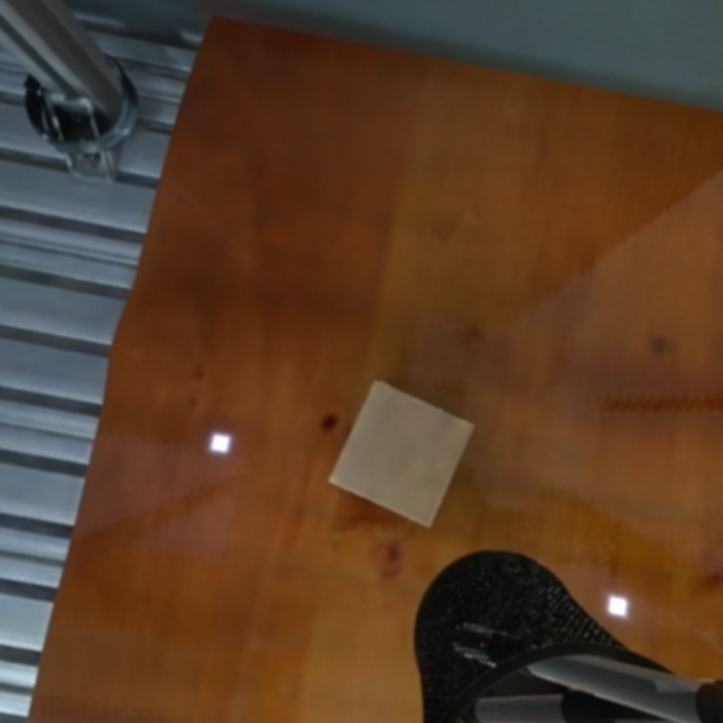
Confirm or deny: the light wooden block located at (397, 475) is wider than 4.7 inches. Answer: No
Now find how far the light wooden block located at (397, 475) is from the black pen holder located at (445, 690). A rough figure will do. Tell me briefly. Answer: About 4 inches.
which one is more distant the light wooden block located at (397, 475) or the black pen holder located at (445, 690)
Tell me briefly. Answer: It would be the light wooden block.
